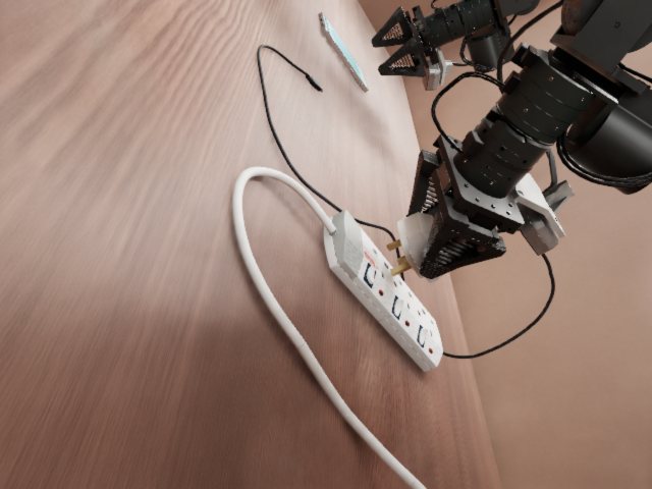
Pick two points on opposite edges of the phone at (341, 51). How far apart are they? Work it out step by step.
Actual size ~ 15.6 cm
Edge pixels: (317, 15), (368, 90)
Apparent size = sqrt((368 - 317)**2 + (90 - 15)**2) = 91 px
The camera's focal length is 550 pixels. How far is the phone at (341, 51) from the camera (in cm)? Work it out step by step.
Distance = focal length * actual size / apparent size = 550 * 15.6 / 91 = 94.3 cm
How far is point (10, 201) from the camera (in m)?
0.229
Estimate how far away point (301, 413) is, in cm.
35.3
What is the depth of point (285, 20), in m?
0.742
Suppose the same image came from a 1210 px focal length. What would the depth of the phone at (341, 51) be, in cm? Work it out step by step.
Distance = focal length * actual size / apparent size = 1210 * 15.6 / 91 = 207.4 cm
